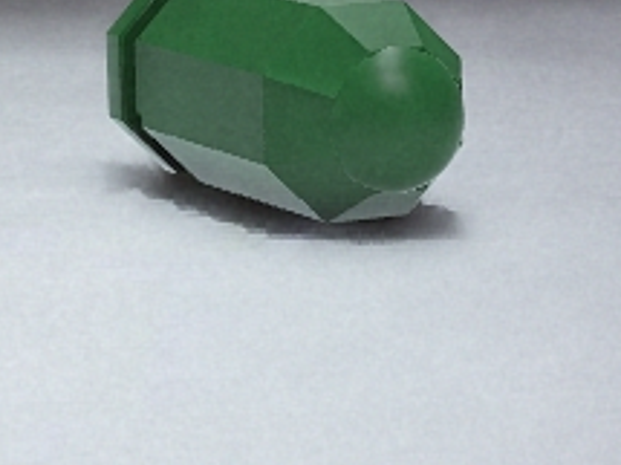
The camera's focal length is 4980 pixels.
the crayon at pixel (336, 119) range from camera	15.0in
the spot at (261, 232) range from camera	15.3in
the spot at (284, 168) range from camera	15.2in
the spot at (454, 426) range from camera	12.4in
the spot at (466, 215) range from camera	15.5in
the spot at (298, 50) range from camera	15.1in
